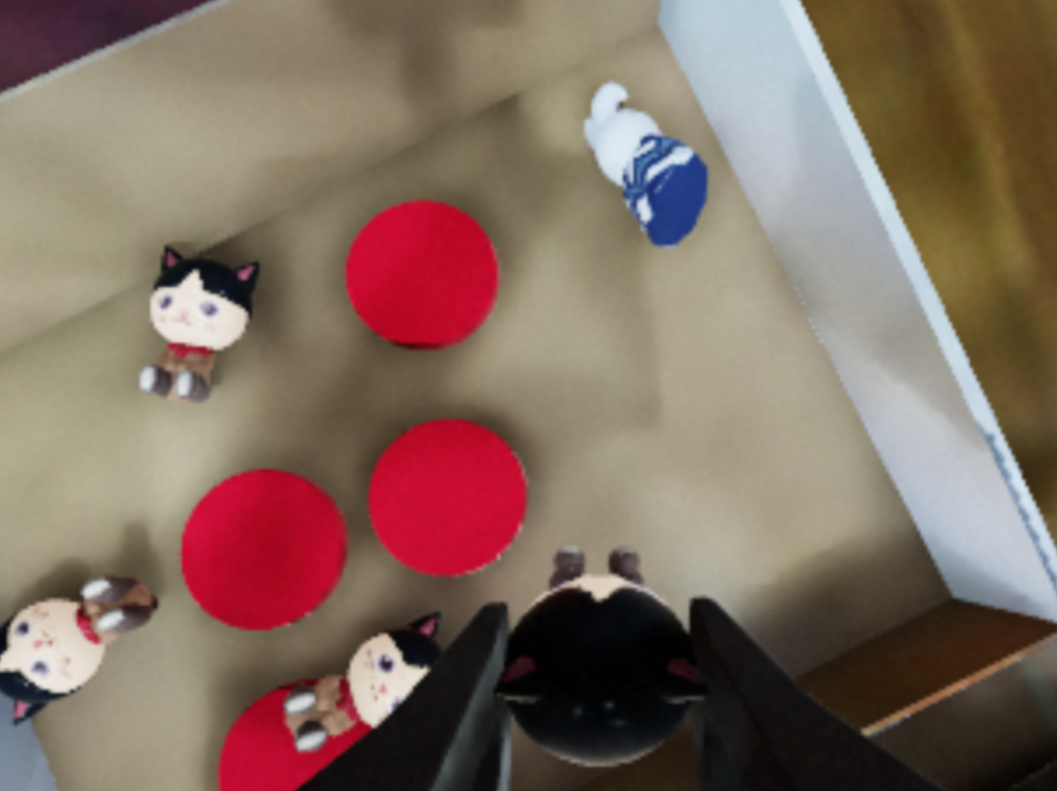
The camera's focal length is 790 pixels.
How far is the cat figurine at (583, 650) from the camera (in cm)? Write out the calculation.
Physical size ≈ 2.4 cm
Edge pixels: (546, 593), (649, 752)
Size in pixels = √((649 − 546)² + (752 − 593)²) = 189 px
Distance from the camera = focal length × physical size / size in pixels = 790 × 2.4 / 189 = 10.0 cm
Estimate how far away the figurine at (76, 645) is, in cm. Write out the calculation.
Physical size ≈ 2.2 cm
Edge pixels: (52, 602), (94, 675)
Size in pixels = √((94 − 52)² + (675 − 602)²) = 84 px
Distance from the camera = focal length × physical size / size in pixels = 790 × 2.2 / 84 = 20.7 cm
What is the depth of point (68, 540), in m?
0.230
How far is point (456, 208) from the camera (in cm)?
24.0
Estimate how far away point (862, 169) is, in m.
0.182
